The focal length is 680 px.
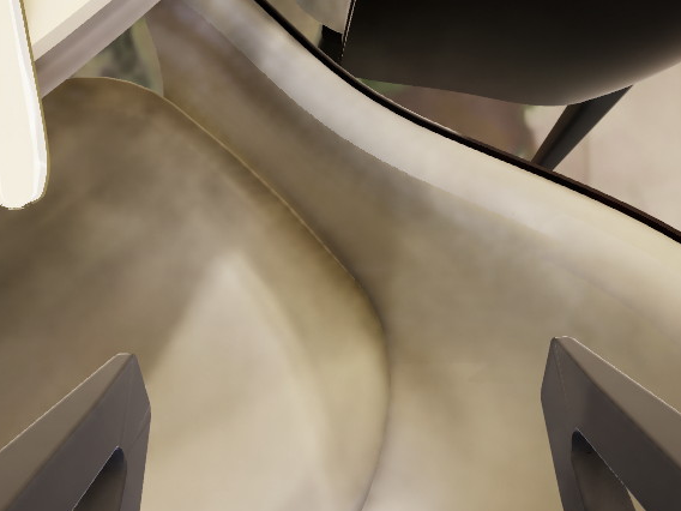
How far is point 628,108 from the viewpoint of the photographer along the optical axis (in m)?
1.146

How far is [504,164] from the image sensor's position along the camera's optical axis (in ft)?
1.166

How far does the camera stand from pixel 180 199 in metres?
0.515

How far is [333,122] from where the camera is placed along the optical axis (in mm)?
412

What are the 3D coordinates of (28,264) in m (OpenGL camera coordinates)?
(-0.220, -0.006, -0.479)

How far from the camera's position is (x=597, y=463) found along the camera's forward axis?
0.329 ft

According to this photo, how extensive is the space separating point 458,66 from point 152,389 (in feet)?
1.280

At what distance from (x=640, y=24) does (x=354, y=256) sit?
0.944 feet

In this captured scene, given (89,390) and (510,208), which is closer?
(89,390)

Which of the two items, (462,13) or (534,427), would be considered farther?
(462,13)

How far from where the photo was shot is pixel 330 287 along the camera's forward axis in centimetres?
52.7

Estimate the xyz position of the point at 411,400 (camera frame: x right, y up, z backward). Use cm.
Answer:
(5.1, -10.3, -48.3)

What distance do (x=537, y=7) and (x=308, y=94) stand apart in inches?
8.61

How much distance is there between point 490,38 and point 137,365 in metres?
0.525

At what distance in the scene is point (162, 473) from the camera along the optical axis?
45.9 centimetres

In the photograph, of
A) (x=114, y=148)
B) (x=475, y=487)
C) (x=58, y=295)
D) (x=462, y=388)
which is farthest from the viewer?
(x=114, y=148)

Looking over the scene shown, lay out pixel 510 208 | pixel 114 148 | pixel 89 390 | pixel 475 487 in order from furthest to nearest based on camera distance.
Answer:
1. pixel 114 148
2. pixel 475 487
3. pixel 510 208
4. pixel 89 390

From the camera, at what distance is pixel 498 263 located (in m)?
0.353

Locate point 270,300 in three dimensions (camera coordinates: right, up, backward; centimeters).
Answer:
(-5.2, -3.4, -50.9)

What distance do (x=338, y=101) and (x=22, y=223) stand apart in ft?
0.813

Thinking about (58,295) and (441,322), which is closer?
(441,322)

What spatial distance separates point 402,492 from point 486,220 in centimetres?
20.8

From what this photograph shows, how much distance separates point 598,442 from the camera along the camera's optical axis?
0.298 ft
